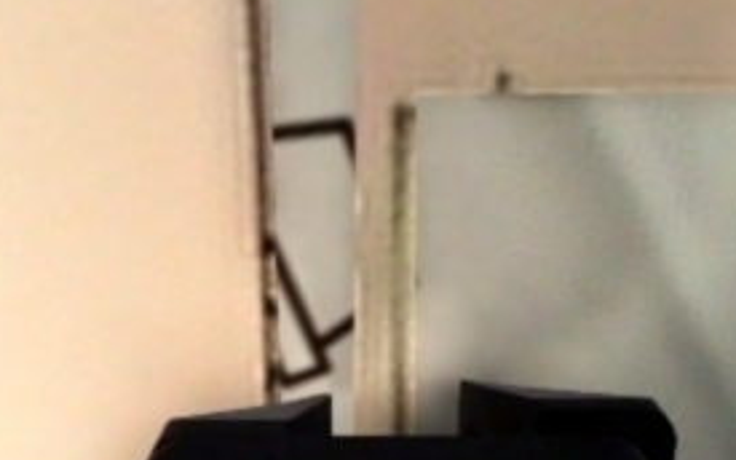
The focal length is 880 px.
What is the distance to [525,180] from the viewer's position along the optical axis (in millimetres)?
203

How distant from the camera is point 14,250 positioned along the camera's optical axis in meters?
0.206

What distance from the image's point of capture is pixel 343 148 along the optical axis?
20.2 centimetres

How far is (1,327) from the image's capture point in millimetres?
211

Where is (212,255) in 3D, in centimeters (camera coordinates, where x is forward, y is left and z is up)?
(20.6, 3.6, -0.6)

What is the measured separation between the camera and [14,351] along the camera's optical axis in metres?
0.212

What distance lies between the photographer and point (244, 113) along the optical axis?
0.652 feet

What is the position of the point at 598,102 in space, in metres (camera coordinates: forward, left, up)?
(0.199, -0.051, 0.028)

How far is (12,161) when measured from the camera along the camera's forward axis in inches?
7.94

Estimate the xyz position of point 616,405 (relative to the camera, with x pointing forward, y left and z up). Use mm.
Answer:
(125, -36, -26)

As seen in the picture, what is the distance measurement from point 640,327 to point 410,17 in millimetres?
91

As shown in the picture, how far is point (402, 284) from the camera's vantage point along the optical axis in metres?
0.208

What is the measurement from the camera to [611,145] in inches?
7.93

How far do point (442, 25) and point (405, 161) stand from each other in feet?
0.099
